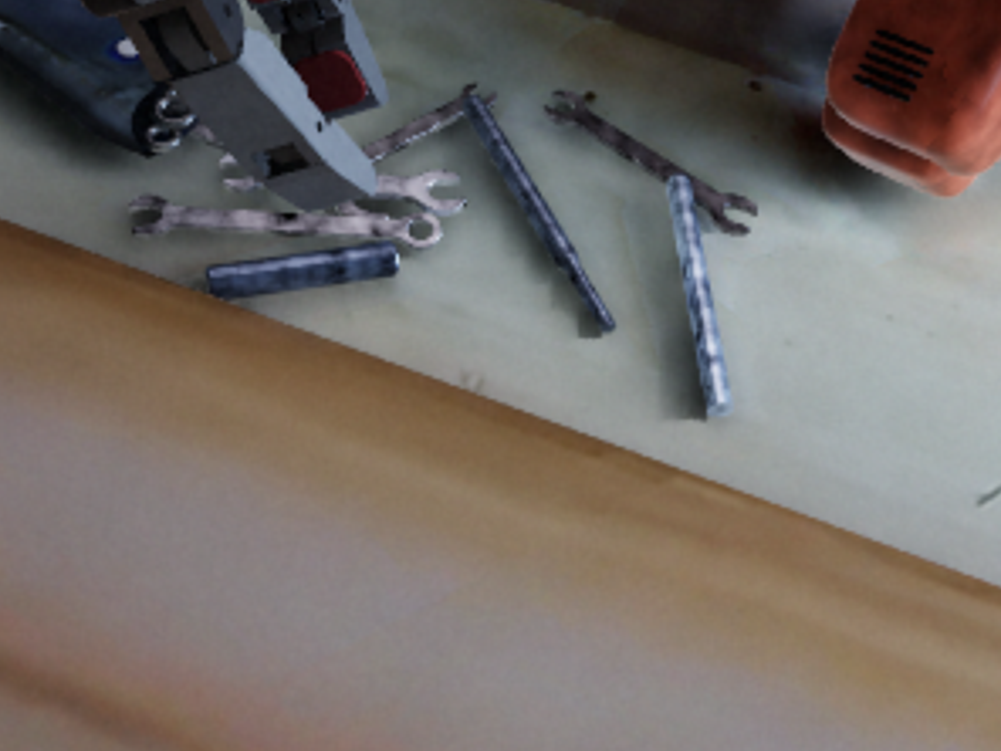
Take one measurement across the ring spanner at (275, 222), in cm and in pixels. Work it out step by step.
Actual span ≈ 13.5 cm
Opposite edges: (159, 218), (438, 229)
Apparent span = √((438 - 159)² + (229 - 218)²) = 279 px
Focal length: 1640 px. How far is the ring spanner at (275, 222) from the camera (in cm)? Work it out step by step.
Distance from the camera = focal length × actual span / apparent span = 1640 × 13.5 / 279 = 79.4 cm
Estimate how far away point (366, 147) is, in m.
0.831
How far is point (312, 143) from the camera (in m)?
0.707
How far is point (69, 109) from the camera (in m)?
0.811
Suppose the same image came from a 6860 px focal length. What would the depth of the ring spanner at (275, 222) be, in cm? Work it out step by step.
Distance from the camera = focal length × actual span / apparent span = 6860 × 13.5 / 279 = 331.9 cm
